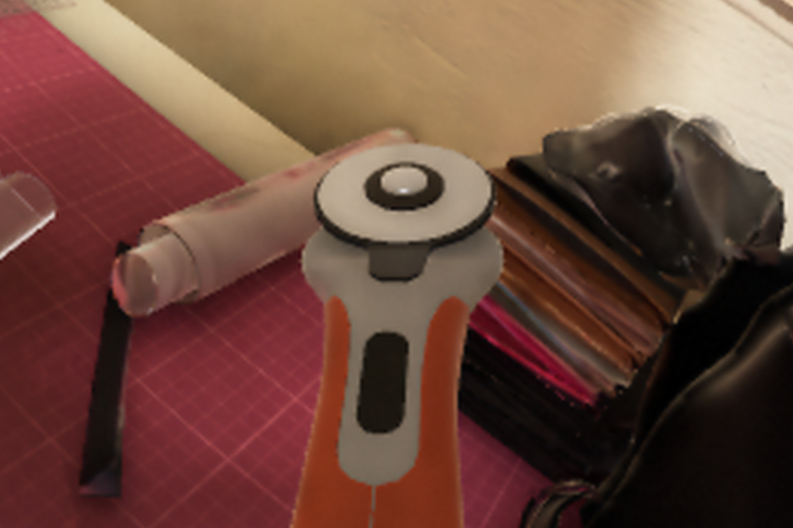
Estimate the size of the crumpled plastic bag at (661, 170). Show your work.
Actual size ≈ 9.0 cm
Edges: (604, 118), (762, 262)
Size in pixels = √((762 − 604)² + (262 − 118)²) = 214 px
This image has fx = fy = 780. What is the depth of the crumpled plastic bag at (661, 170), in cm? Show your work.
Depth = focal length × actual size / size in pixels = 780 × 9.0 / 214 = 32.8 cm
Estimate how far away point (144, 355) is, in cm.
30.7
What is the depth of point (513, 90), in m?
0.499
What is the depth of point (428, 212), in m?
0.192
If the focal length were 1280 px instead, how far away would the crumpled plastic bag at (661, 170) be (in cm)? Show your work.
Depth = focal length × actual size / size in pixels = 1280 × 9.0 / 214 = 53.8 cm
